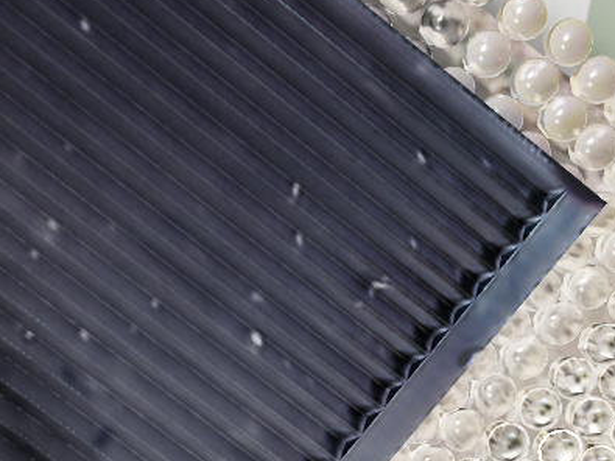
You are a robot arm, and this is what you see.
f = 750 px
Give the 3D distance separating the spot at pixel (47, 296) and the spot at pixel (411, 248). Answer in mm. It comes to 52 mm.
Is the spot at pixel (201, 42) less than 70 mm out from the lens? no
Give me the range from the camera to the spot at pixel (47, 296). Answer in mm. Estimated at 101 mm.
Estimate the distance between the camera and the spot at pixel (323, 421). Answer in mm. About 111 mm from the camera.
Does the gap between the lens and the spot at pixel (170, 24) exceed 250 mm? no
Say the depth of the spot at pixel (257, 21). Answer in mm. Roughly 104 mm.
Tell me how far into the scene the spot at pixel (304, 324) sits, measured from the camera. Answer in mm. It's 110 mm away.
